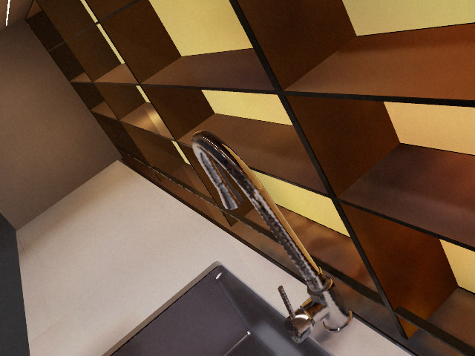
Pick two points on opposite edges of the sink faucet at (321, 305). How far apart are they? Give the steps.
Physical span ≈ 5.9 cm
Edge pixels: (310, 315), (338, 291)
Span in pixels = √((338 − 310)² + (315 − 291)²) = 37 px
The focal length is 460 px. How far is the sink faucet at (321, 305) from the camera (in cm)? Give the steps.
Depth = focal length × physical span / span in pixels = 460 × 5.9 / 37 = 73.4 cm
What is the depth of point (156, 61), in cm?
103.0
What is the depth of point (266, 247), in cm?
104.1
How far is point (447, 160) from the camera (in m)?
0.52
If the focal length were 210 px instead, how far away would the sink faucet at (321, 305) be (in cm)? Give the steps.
Depth = focal length × physical span / span in pixels = 210 × 5.9 / 37 = 33.5 cm
